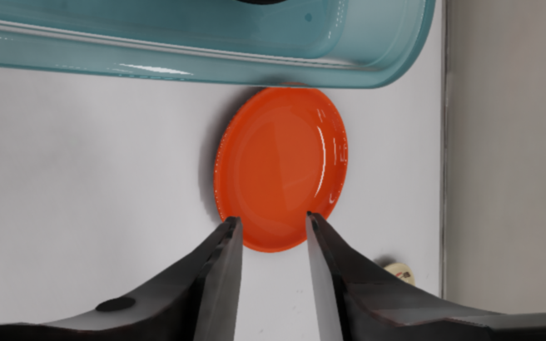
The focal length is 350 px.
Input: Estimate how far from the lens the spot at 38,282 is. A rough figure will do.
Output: 22 cm.
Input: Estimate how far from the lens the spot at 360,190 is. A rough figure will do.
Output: 41 cm.
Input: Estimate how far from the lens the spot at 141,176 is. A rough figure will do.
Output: 25 cm.
